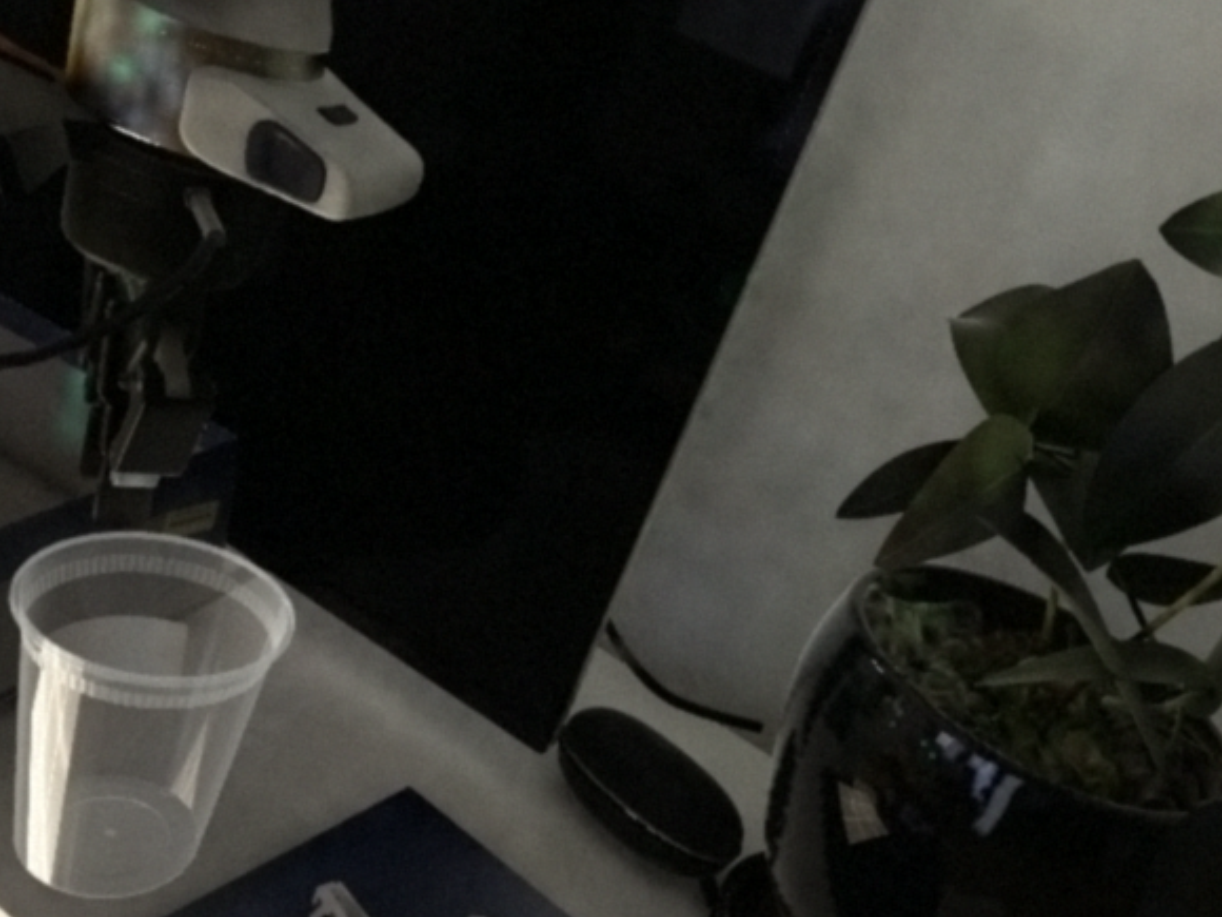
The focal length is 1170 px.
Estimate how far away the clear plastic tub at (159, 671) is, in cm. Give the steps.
True size ≈ 17.1 cm
Edge pixels: (151, 533), (157, 887)
Size in pixels = sqrt((157 - 151)^2 + (887 - 533)^2) = 354 px
Depth = focal length * true size / size in pixels = 1170 * 17.1 / 354 = 56.5 cm
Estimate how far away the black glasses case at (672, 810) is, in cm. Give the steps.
True size ≈ 6.5 cm
Edge pixels: (630, 849), (711, 777)
Size in pixels = sqrt((711 - 630)^2 + (849 - 777)^2) = 108 px
Depth = focal length * true size / size in pixels = 1170 * 6.5 / 108 = 70.4 cm
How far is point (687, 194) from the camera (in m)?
0.603
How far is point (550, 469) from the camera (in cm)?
67.1
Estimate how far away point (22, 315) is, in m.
0.744
